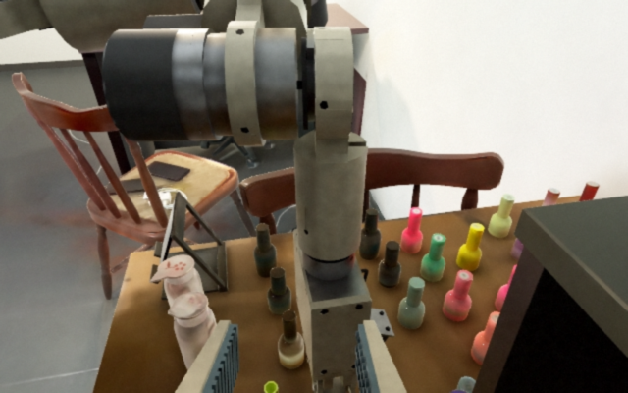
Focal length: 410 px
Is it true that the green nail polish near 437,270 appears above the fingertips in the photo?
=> yes
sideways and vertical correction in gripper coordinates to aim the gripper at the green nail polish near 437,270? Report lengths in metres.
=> right: 0.171 meters, down: 0.115 meters
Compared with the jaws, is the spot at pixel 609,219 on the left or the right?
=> right
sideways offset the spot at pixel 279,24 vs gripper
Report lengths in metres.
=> left: 0.014 meters
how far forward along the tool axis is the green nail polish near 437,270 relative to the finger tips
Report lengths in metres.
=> about 0.371 meters
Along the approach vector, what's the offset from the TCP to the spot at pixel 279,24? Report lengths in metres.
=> about 0.108 meters
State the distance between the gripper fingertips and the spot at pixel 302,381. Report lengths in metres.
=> about 0.317 meters
